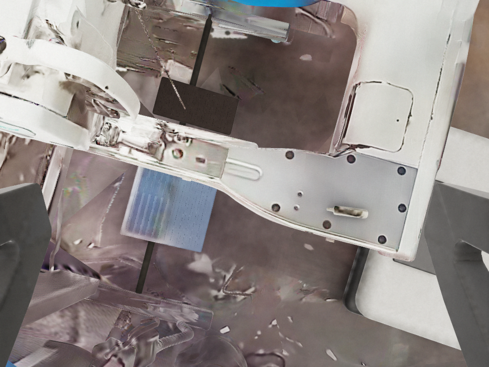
How distant is point (37, 35) from the gripper fingertips? Approximately 158 millimeters
Where is the square cover plate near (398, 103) left-right relative to the gripper fingers, and how far? 148 millimeters to the right
What lateral offset separates point (224, 178) from the gripper's fingertips? 17 millimeters to the left
Would a move to the left bring the gripper in line with point (447, 31)? (Y/N) N
Along the gripper's pointing direction, how far is the fingertip plane from the square cover plate? Approximately 318 millimeters
